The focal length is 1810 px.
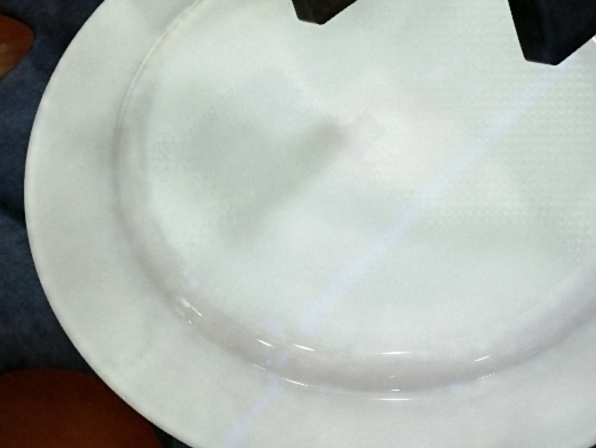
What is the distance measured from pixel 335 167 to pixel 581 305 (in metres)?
0.072

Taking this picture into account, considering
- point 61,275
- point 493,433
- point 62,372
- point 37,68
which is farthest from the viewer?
point 37,68

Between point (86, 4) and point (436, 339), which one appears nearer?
point (436, 339)

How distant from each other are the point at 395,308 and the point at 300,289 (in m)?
0.024

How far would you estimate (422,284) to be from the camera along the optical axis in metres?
0.441

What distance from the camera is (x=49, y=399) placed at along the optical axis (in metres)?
0.766

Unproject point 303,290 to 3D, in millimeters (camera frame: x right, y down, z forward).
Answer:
(1, 16, 442)

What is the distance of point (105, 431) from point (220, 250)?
320mm

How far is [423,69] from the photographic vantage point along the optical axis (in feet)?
1.560

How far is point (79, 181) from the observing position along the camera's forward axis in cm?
47.3

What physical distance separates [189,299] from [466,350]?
0.227ft

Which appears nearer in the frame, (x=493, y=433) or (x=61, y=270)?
(x=493, y=433)

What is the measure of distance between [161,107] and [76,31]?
1.242 ft

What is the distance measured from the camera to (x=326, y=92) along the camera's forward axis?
474 mm

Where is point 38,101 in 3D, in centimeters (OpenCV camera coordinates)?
(-11.7, -5.5, 81.6)

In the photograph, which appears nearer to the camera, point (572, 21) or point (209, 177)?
point (572, 21)

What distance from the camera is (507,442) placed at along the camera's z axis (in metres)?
0.426

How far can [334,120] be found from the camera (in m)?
0.469

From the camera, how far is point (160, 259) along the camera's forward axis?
451 millimetres

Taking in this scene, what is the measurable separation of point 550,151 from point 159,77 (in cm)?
10.5

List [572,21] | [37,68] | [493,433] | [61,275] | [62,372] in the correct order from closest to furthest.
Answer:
1. [572,21]
2. [493,433]
3. [61,275]
4. [62,372]
5. [37,68]

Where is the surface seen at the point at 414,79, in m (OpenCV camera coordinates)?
(0.031, -0.038, 0.474)

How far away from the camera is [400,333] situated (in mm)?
433
